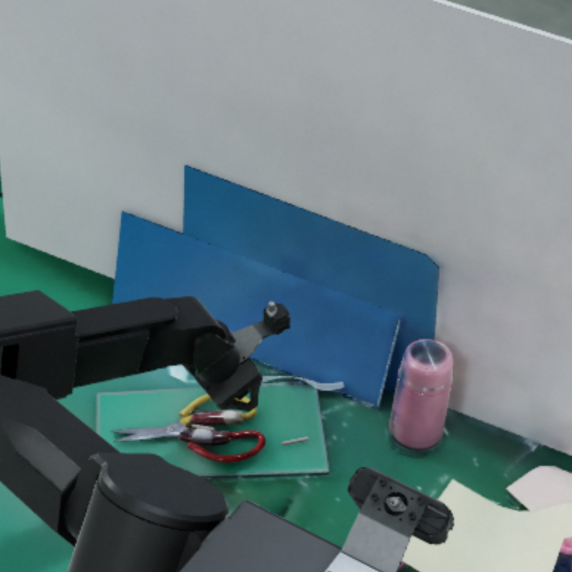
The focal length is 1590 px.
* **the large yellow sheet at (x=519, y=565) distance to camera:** 1.97m
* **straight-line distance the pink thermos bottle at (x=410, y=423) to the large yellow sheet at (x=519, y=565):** 0.25m
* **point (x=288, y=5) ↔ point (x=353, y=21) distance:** 0.08m
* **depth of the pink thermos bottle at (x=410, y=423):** 2.10m
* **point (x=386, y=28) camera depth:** 1.86m
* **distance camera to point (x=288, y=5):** 1.91m
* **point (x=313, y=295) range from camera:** 2.17m
